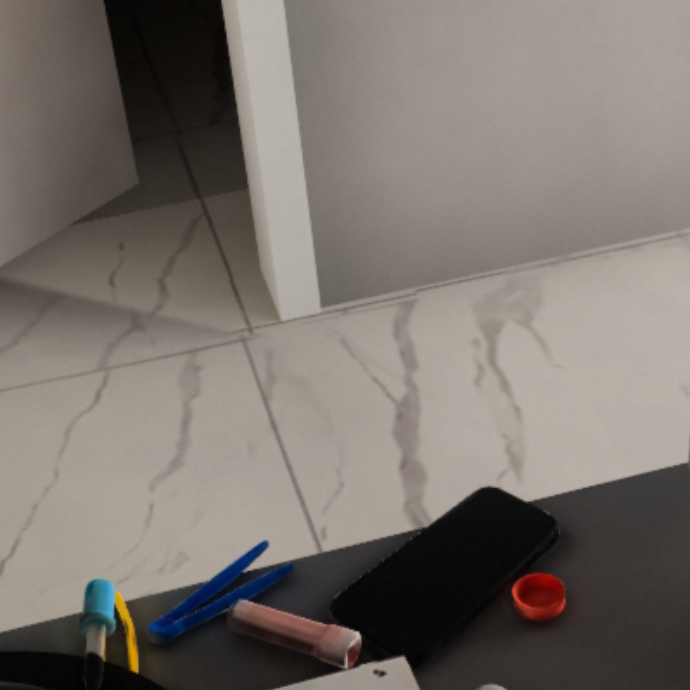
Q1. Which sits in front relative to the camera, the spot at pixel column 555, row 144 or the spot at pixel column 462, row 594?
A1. The spot at pixel column 462, row 594.

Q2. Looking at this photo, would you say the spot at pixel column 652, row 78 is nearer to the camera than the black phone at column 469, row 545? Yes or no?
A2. No.

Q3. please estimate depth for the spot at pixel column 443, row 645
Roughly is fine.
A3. 100 centimeters.

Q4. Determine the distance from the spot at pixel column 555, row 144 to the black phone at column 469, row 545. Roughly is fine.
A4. 168 centimeters.

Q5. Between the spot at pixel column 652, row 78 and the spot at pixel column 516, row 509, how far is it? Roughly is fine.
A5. 169 centimeters.

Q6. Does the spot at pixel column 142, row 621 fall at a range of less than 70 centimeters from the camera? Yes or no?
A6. No.

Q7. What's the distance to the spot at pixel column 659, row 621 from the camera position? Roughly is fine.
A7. 100 centimeters.

